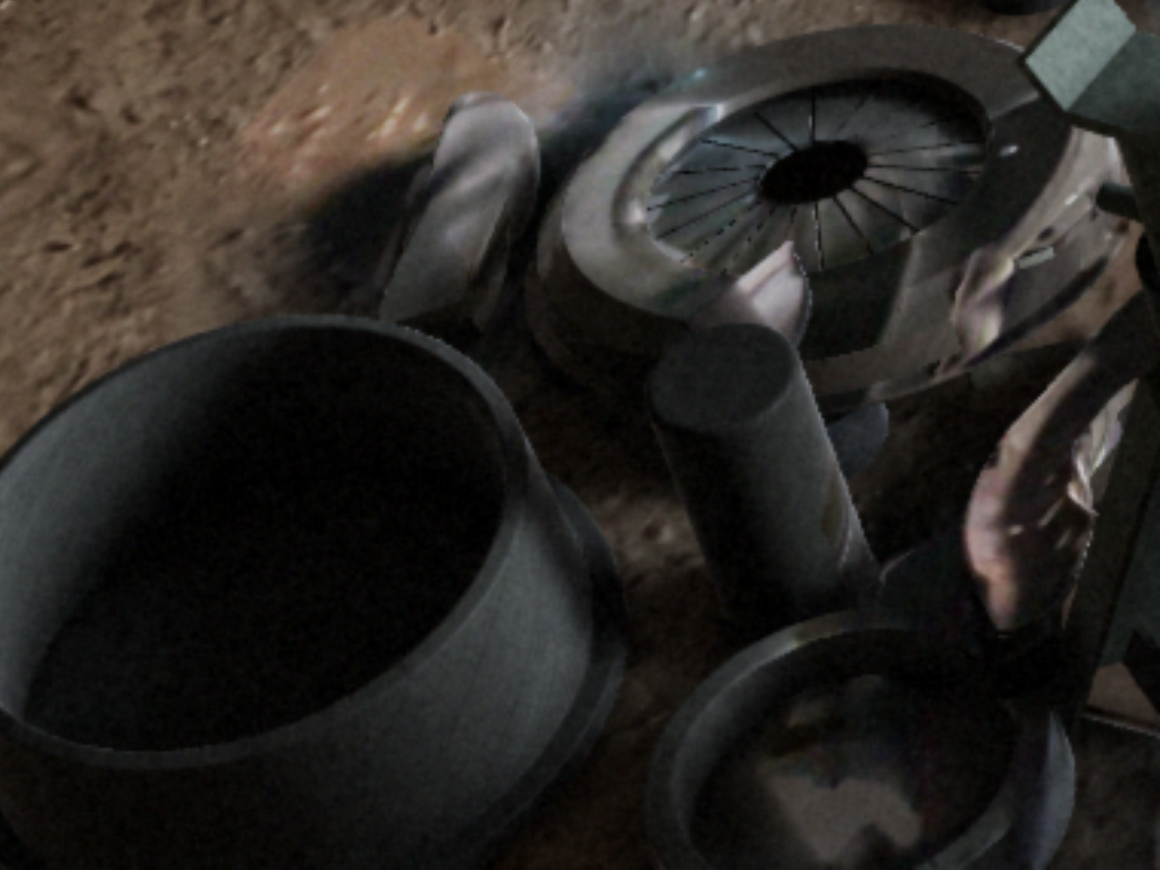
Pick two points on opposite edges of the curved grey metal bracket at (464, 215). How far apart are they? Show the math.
Physical size ≈ 4.0 cm
Endpoints: (420, 201), (519, 234)
Apparent size = √((519 − 420)² + (234 − 201)²) = 104 px
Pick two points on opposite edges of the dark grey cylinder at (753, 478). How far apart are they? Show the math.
Physical size ≈ 5.5 cm
Endpoints: (683, 505), (832, 450)
Apparent size = √((832 − 683)² + (505 − 450)²) = 159 px
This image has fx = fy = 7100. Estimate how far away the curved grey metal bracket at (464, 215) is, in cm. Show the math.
Distance from the camera = focal length × physical size ÷ apparent size = 7100 × 4.0 ÷ 104 = 273.1 cm
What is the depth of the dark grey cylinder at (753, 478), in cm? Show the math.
Distance from the camera = focal length × physical size ÷ apparent size = 7100 × 5.5 ÷ 159 = 245.6 cm
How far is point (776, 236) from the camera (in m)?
2.60
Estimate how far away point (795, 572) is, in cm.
248.5
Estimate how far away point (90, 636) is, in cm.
262.0
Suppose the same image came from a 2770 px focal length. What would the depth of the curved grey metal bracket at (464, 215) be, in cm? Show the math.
Distance from the camera = focal length × physical size ÷ apparent size = 2770 × 4.0 ÷ 104 = 106.5 cm
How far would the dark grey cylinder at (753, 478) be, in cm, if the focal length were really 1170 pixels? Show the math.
Distance from the camera = focal length × physical size ÷ apparent size = 1170 × 5.5 ÷ 159 = 40.5 cm
